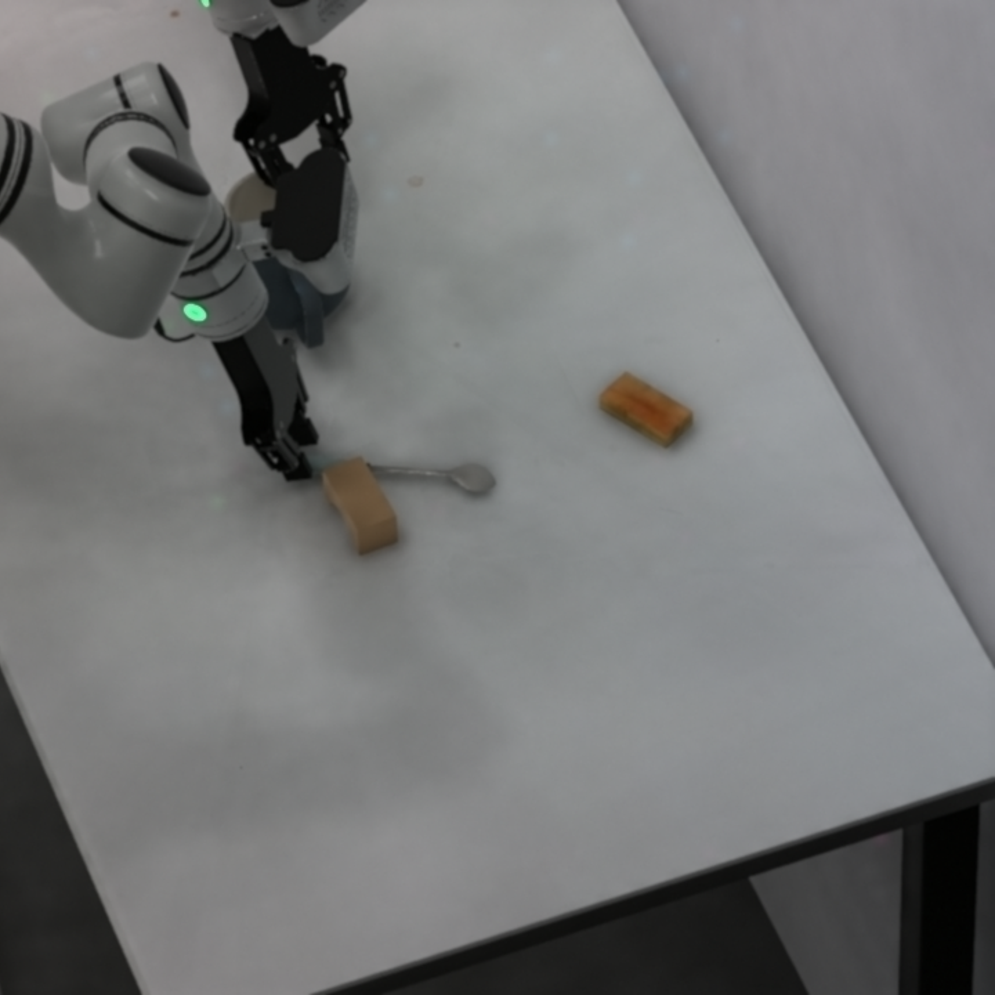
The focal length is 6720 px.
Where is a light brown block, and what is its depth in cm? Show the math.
Pixel: (373, 535)
Edges: (336, 464), (384, 547)
Size in pixels = sqrt((384 - 336)**2 + (547 - 464)**2) = 96 px
Physical size ~ 6.6 cm
Distance from the camera = focal length * physical size / size in pixels = 6720 * 6.6 / 96 = 462.0 cm
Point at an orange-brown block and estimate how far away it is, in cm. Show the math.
Pixel: (652, 409)
Edges: (608, 387), (684, 433)
Size in pixels = sqrt((684 - 608)**2 + (433 - 387)**2) = 89 px
Physical size ~ 6.1 cm
Distance from the camera = focal length * physical size / size in pixels = 6720 * 6.1 / 89 = 460.6 cm
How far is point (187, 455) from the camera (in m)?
4.555
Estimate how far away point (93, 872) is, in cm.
434.2
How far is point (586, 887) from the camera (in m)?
4.289
